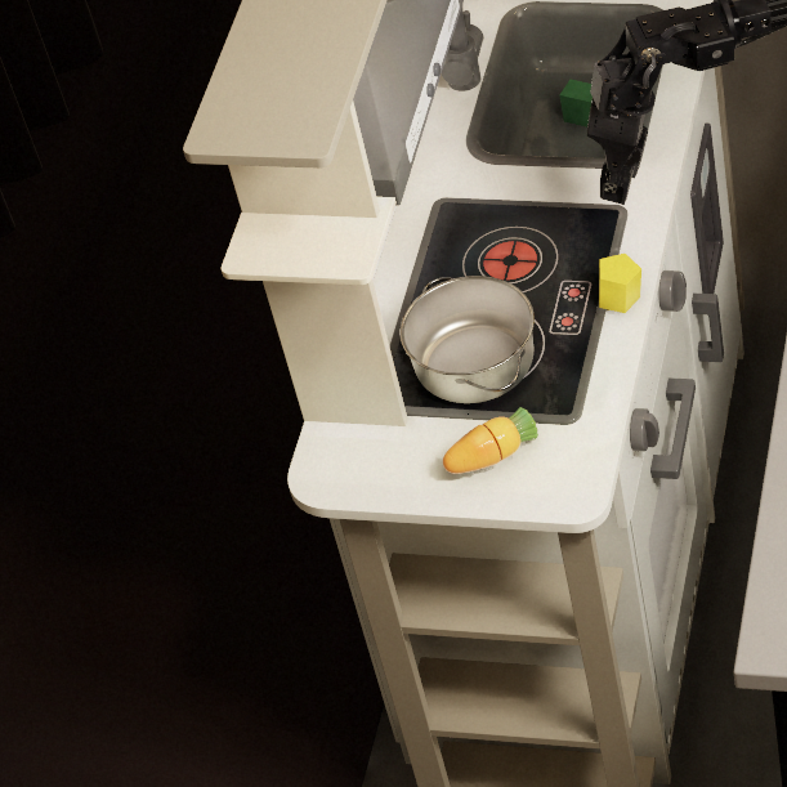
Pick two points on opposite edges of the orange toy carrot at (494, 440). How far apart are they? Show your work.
Real size: about 8.8 cm
Opposite edges: (444, 466), (534, 421)
Size in pixels = sqrt((534 - 444)^2 + (466 - 421)^2) = 101 px
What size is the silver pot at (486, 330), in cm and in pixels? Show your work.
Real size: about 11.8 cm
Opposite edges: (400, 339), (532, 339)
Size in pixels = 532 - 400 = 132 px
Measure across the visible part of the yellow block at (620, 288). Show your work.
Real size: about 5.4 cm
Opposite edges: (620, 253), (620, 312)
Size in pixels = 312 - 253 = 59 px
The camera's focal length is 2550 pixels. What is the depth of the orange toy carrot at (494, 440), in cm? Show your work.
Depth = focal length * real size / size in pixels = 2550 * 8.8 / 101 = 222.2 cm
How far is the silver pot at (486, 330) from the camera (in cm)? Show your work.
Depth = focal length * real size / size in pixels = 2550 * 11.8 / 132 = 228.0 cm
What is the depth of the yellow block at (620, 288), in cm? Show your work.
Depth = focal length * real size / size in pixels = 2550 * 5.4 / 59 = 233.4 cm
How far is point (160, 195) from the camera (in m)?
3.342
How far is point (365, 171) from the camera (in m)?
2.051
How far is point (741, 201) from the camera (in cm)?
323.3
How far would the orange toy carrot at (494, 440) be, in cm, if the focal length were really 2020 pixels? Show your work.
Depth = focal length * real size / size in pixels = 2020 * 8.8 / 101 = 176.0 cm
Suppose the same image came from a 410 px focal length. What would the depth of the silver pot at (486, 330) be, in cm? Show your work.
Depth = focal length * real size / size in pixels = 410 * 11.8 / 132 = 36.7 cm
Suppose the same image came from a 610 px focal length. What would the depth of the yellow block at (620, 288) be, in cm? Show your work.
Depth = focal length * real size / size in pixels = 610 * 5.4 / 59 = 55.8 cm
